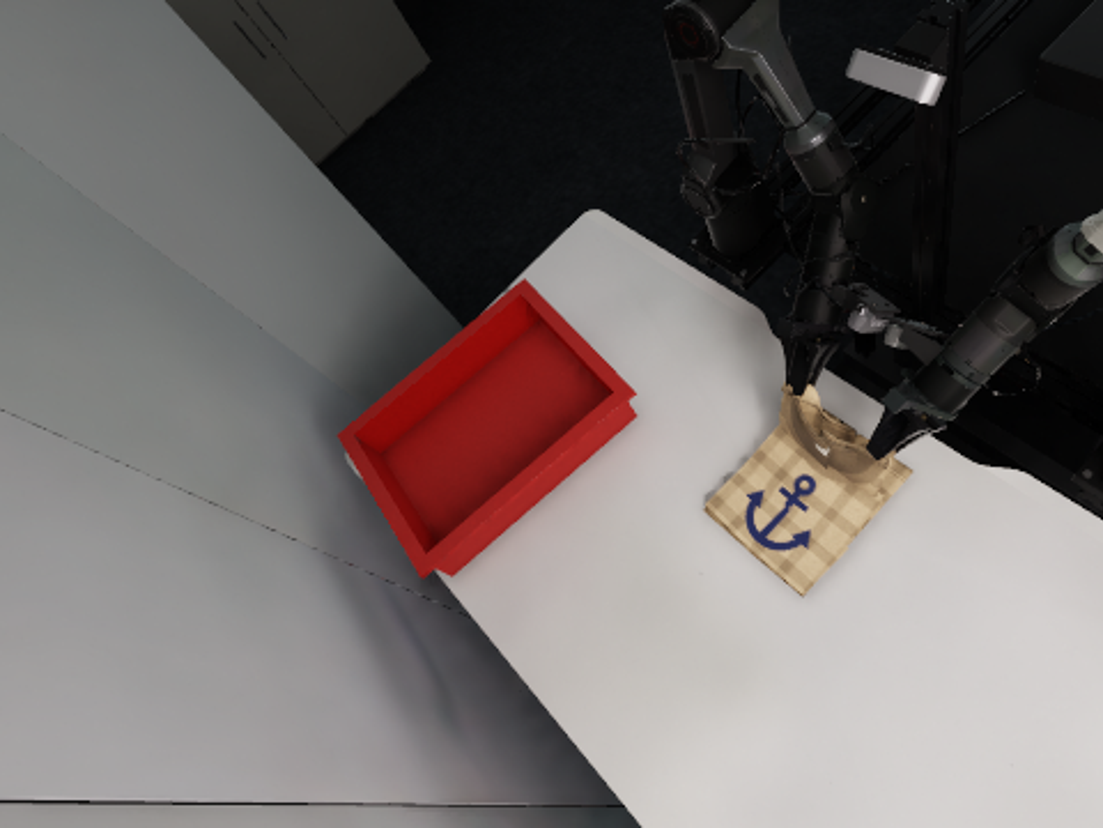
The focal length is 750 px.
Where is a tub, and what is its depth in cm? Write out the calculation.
Location: (499, 445)
Edges: (383, 515), (585, 340)
Span in pixels = sqrt((585 - 383)**2 + (515 - 340)**2) = 267 px
Real span ~ 37.9 cm
Depth = focal length * real span / span in pixels = 750 * 37.9 / 267 = 106.5 cm
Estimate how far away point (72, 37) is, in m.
1.009
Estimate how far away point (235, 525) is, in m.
0.944
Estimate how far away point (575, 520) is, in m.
1.041
